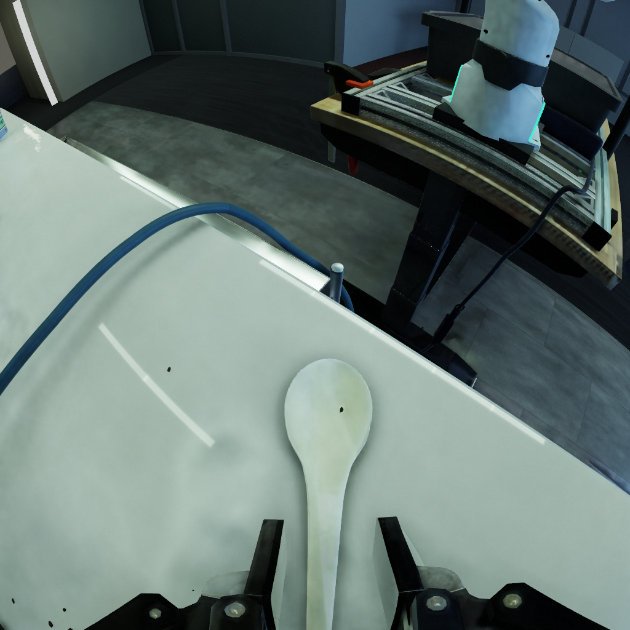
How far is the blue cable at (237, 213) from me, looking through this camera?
214 mm

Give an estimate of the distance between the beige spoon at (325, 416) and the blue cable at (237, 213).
150 mm

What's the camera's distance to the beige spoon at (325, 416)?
140 mm

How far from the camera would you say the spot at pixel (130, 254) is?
191 mm

